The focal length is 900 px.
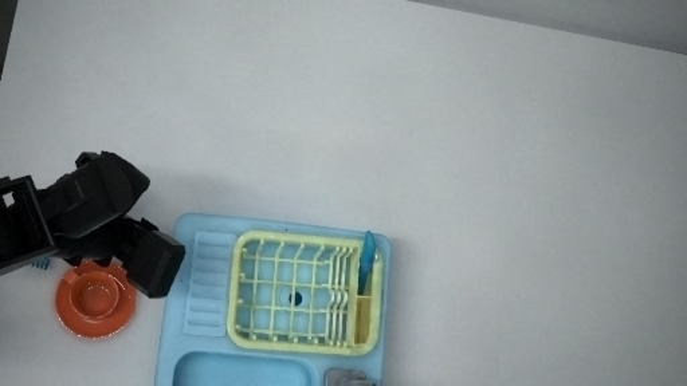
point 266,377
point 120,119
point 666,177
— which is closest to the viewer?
point 266,377

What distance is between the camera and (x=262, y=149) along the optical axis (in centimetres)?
122.3

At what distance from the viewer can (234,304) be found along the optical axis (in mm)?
1066

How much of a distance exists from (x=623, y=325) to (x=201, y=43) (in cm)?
70.6

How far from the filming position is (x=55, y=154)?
117.2cm

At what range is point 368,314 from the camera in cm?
110.7

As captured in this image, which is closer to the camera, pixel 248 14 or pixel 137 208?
pixel 137 208

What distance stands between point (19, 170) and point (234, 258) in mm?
317

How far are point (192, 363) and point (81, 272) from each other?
18.6 centimetres

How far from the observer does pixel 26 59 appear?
119.2cm

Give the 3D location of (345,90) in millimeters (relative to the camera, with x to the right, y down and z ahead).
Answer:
(3, -144, 1263)

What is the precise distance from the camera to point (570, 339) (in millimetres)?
1245

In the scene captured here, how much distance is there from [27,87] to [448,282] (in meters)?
0.62

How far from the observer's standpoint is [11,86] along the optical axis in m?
1.18

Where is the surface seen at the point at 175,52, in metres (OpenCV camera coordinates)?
(-0.230, -0.191, 1.230)

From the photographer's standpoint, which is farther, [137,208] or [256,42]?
[256,42]

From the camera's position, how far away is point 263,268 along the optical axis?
114.7 cm
